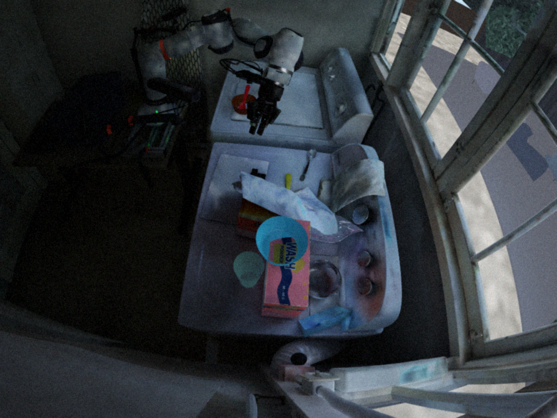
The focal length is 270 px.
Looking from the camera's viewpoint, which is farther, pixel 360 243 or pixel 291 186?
pixel 291 186

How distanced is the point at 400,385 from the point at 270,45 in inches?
38.51

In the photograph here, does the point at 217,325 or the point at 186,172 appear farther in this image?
the point at 186,172

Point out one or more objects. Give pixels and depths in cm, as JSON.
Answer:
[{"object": "blue bowl", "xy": [278, 226], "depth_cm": 64.8}, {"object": "large white cloth", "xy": [290, 201], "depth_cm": 78.9}, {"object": "small towel", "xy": [344, 191], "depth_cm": 90.8}, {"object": "tumbler", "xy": [251, 260], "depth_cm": 74.8}]

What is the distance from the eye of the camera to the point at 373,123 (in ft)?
4.383

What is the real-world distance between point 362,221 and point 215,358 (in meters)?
1.252

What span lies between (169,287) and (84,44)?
182.8 centimetres

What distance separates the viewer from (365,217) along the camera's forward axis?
0.800 m

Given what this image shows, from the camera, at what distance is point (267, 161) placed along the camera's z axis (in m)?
1.051

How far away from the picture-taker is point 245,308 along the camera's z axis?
0.754 metres

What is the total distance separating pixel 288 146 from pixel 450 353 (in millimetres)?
1037

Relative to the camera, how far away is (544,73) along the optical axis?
0.344 metres

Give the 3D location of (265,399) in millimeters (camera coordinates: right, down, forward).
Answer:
(-27, 381, 435)

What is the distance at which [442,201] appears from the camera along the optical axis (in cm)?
81.9

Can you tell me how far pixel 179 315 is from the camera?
713 mm

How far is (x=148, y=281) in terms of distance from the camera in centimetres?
160.6

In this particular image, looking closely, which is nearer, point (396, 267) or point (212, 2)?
point (396, 267)

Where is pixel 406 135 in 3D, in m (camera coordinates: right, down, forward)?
(0.549, -0.316, 1.018)
